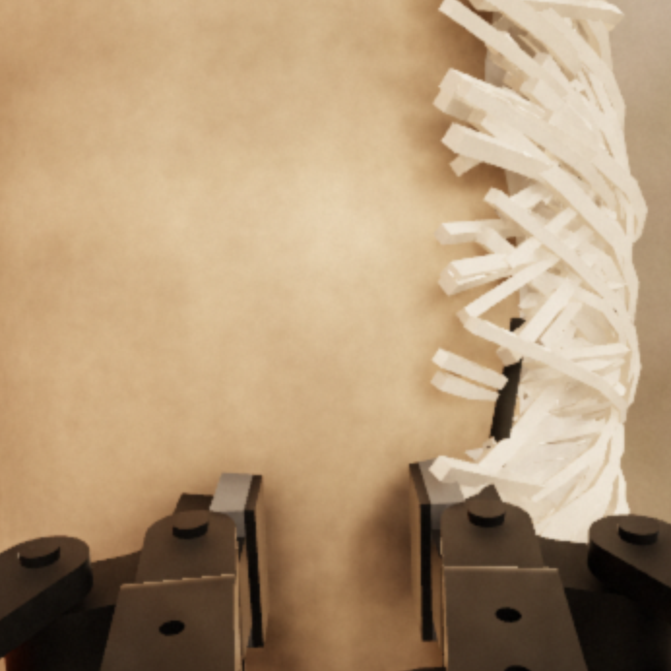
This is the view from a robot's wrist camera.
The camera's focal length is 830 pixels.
How far away from the viewer does pixel <346, 660> sit? Tell me briefly. -> The photo places pixel <346, 660> at a depth of 13.1 centimeters.
How far away from the viewer does pixel <307, 462> sit? Tell me briefly. -> The photo places pixel <307, 462> at a depth of 12.8 centimeters.
How far away from the viewer does pixel <154, 101> sit? Tell me briefly. -> The photo places pixel <154, 101> at a depth of 12.8 centimeters.
How far away from the viewer does pixel <384, 202> sit? Tell me briefly. -> The photo places pixel <384, 202> at a depth of 12.3 centimeters.
How far away from the viewer does pixel <466, 359> sit? Tell me briefly. -> The photo places pixel <466, 359> at a depth of 13.1 centimeters.
How far away from the viewer does pixel <158, 495> sit? Tell me briefly. -> The photo places pixel <158, 495> at a depth of 13.6 centimeters.
